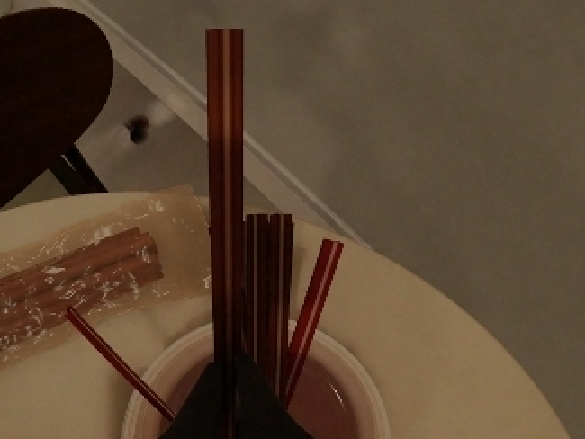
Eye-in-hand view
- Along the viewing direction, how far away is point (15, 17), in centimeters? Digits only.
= 37.6
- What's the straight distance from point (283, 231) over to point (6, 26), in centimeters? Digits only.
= 38.3
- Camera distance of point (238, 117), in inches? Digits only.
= 3.3
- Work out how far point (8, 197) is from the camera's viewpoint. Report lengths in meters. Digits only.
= 0.521
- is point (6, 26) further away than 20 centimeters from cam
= Yes.
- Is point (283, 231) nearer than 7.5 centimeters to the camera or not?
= No.
